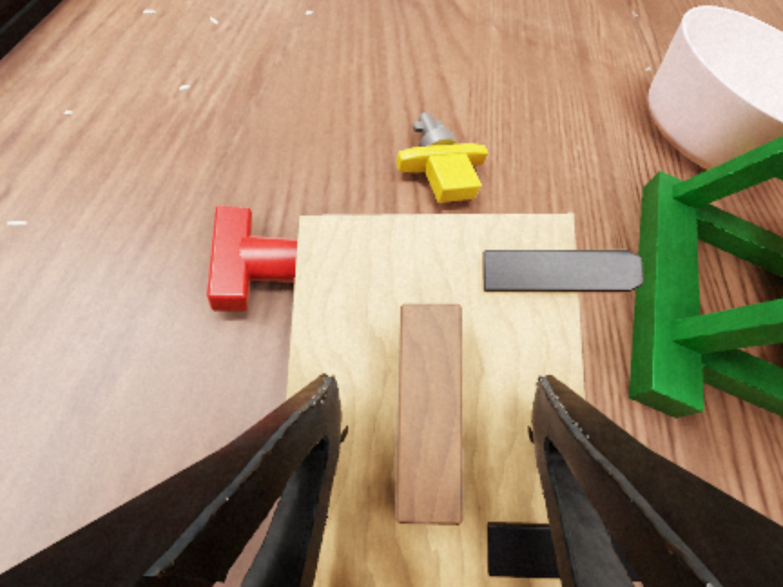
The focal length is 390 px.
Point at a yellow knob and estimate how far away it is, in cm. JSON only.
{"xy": [443, 174], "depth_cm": 17.6}
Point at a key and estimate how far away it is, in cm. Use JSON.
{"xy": [231, 283], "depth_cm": 12.8}
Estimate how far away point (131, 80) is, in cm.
17.8
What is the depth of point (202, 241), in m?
0.150
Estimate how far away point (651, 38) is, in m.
0.326
